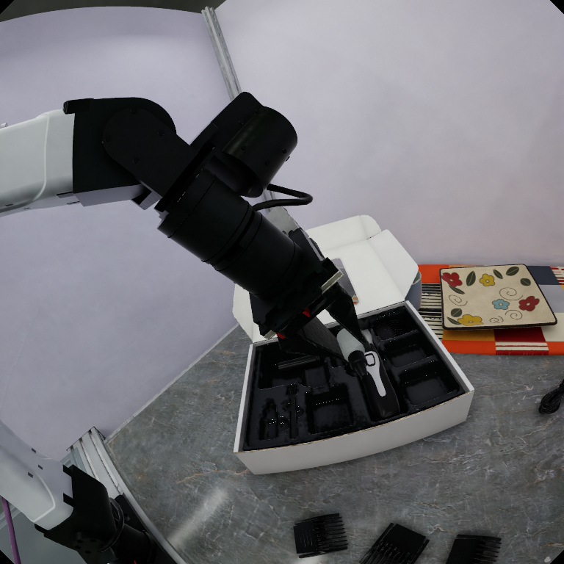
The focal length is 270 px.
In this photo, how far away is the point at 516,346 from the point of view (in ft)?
0.93

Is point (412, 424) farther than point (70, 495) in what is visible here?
Yes

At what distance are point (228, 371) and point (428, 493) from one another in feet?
1.29

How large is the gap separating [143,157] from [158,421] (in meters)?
0.45

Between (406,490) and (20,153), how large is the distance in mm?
417

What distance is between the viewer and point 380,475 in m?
0.23

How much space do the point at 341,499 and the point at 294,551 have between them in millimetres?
78

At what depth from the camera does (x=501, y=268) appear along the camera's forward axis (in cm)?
43.1

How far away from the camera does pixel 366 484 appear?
0.23m

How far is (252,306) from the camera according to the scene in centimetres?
23.2

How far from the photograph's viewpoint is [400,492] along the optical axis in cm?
20.1

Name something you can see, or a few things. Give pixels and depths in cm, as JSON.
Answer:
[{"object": "beige square plate", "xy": [477, 290], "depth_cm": 43.0}, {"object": "black bundled cord", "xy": [546, 403], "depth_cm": 18.2}, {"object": "black comb attachment", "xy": [403, 553], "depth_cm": 12.9}]

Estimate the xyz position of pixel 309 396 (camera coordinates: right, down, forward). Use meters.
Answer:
(0.035, 0.145, 0.318)

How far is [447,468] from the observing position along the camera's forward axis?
201 mm

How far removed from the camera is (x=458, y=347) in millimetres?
344

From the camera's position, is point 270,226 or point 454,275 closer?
point 270,226

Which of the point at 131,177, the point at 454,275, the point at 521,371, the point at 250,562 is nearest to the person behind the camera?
the point at 131,177

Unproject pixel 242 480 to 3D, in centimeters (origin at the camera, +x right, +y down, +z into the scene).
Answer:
(-4.9, 24.9, 27.0)
